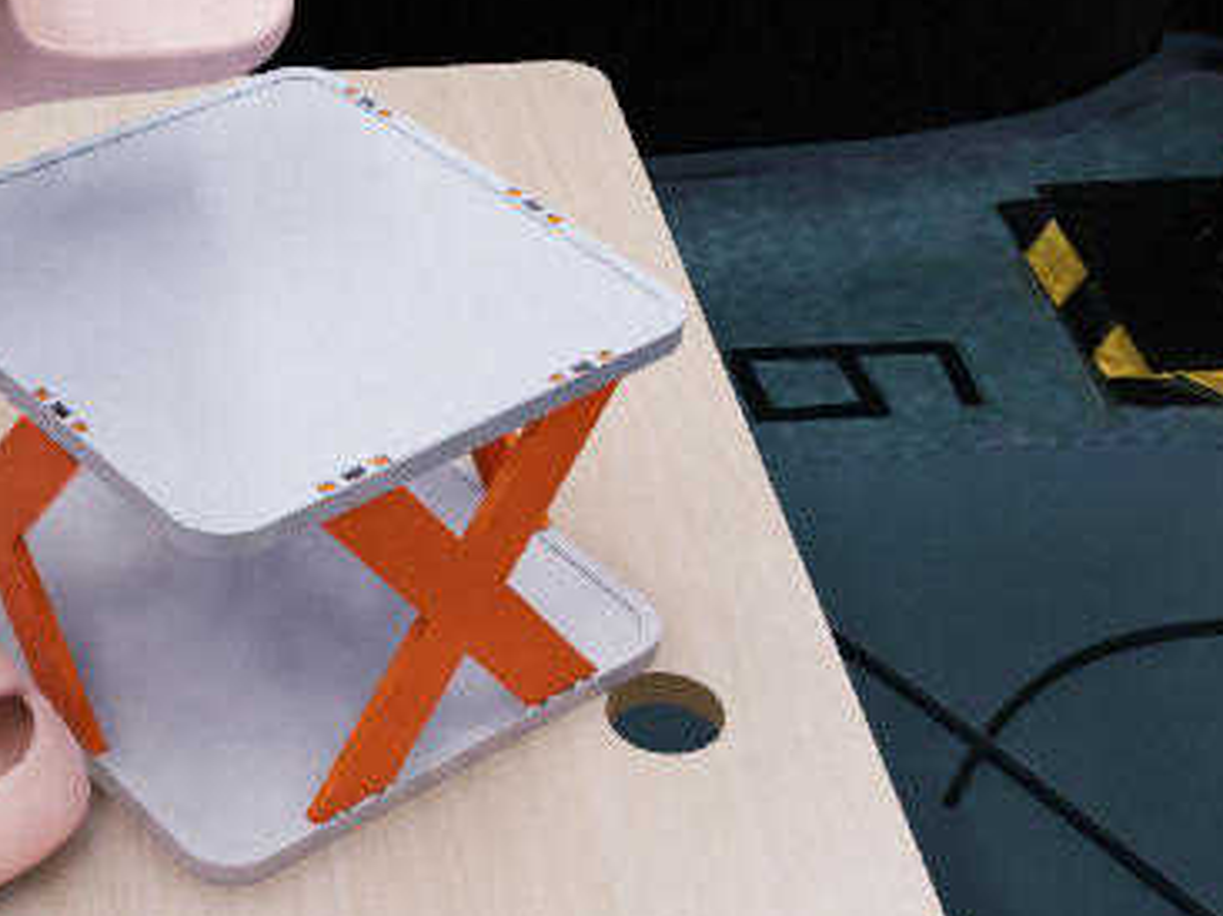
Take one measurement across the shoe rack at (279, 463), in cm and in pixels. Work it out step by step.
Physical span: about 31.0 cm
Edges: (122, 123), (474, 764)
Span in pixels = sqrt((474 - 122)^2 + (764 - 123)^2) = 731 px
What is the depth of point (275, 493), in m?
0.96
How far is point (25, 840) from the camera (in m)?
1.01
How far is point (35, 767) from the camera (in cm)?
102.5
